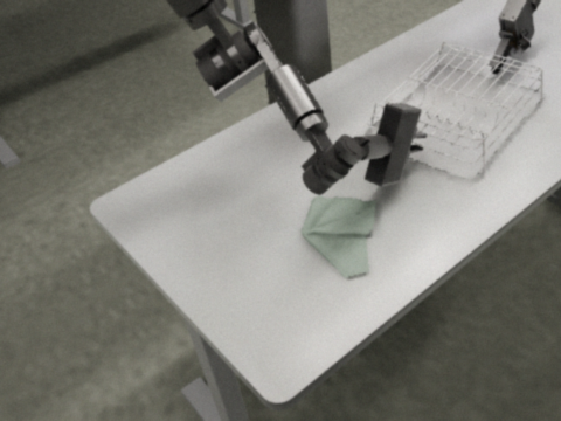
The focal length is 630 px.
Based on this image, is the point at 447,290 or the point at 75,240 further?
the point at 75,240

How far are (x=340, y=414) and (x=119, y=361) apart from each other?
0.733 meters

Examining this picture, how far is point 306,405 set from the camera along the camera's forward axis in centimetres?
186.4

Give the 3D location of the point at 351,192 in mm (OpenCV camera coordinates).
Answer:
(155, -40, 1385)

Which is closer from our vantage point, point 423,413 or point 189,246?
point 189,246

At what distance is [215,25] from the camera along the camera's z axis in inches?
49.22

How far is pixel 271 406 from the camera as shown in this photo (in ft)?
3.435

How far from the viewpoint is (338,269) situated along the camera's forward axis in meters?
1.220

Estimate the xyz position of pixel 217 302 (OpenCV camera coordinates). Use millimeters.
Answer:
(-118, 173, 1205)

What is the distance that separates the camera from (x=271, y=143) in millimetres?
1547

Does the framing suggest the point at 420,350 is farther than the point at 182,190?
Yes

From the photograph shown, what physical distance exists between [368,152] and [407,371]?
951mm

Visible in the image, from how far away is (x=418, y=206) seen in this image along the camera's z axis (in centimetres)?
132.8

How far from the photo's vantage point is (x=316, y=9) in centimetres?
169.9

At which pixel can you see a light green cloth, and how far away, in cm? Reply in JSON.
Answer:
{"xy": [336, 232], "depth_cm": 128.3}

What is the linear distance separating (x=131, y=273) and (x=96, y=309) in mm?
183

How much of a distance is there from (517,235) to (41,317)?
170.0cm

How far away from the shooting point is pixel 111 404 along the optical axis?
1.951 m
